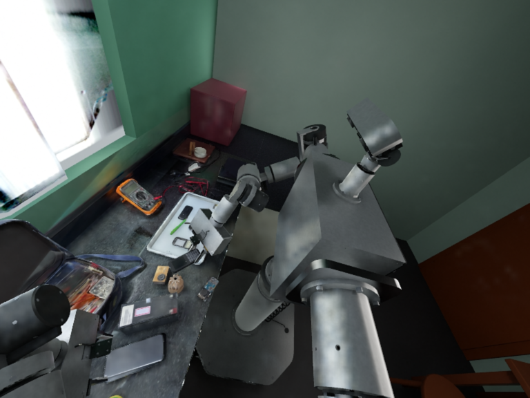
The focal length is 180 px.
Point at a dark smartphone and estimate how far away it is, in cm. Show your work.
Location: (128, 358)
Endpoints: (128, 344), (138, 370)
Span in pixels = √((138 - 128)² + (370 - 344)²) = 28 px
Actual span ≈ 7.8 cm
Depth = focal length × actual span / span in pixels = 180 × 7.8 / 28 = 50.1 cm
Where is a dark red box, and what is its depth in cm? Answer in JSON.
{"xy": [209, 117], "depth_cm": 138.8}
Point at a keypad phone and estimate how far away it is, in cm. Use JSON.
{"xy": [192, 255], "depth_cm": 65.1}
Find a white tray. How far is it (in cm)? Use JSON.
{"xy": [192, 200], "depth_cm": 103.2}
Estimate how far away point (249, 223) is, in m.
1.437
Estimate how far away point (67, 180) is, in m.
0.664
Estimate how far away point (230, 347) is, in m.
1.037
